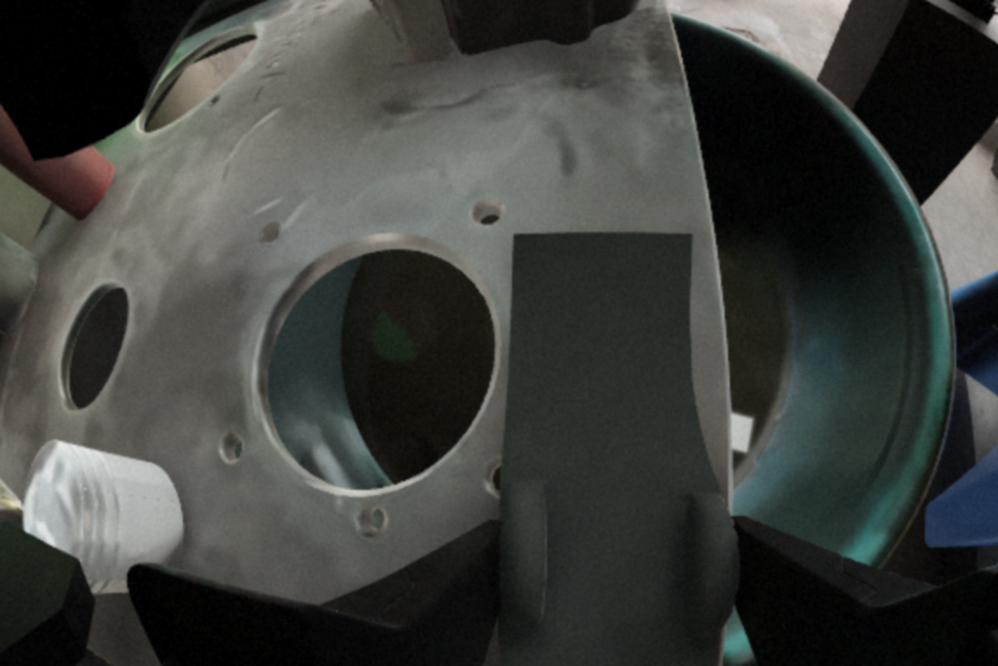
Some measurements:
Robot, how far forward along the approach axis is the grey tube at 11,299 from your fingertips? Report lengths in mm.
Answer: 28 millimetres.
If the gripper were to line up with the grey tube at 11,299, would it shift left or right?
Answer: Left.
